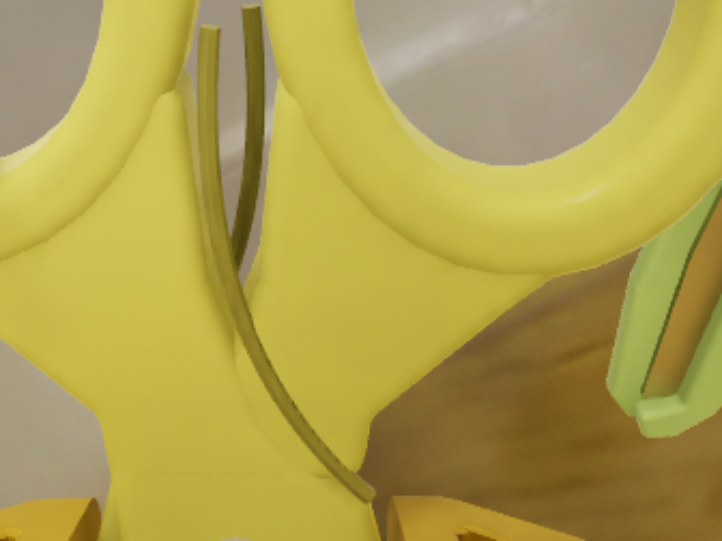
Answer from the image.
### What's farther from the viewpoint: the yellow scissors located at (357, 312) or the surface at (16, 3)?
surface at (16, 3)

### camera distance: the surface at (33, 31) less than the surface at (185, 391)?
No

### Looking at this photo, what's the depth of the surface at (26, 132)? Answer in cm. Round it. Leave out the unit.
25

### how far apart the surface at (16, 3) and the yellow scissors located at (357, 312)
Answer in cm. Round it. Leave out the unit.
19

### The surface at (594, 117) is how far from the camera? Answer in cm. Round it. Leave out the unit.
34

